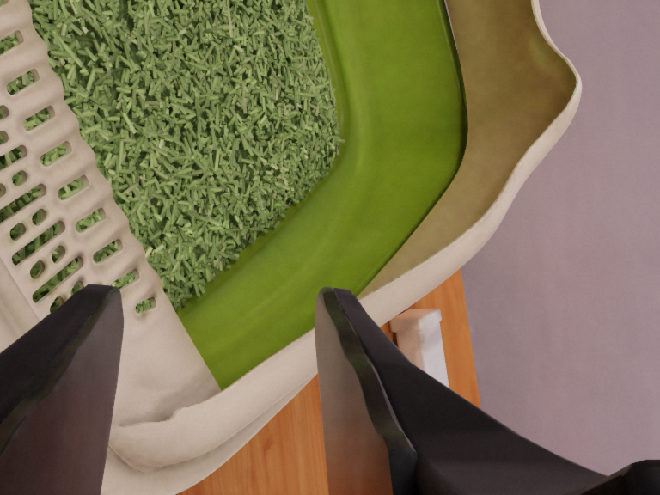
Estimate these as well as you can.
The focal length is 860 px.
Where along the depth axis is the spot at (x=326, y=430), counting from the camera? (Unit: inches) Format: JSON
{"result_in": 5.2}

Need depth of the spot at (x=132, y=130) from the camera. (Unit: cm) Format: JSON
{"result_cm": 38.5}

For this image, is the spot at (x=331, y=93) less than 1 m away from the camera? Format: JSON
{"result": true}

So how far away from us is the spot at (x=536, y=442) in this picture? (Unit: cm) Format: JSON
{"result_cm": 67.4}

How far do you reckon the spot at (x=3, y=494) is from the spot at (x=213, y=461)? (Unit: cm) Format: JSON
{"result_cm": 24.2}

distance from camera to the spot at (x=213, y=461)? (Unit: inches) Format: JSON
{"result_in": 12.5}

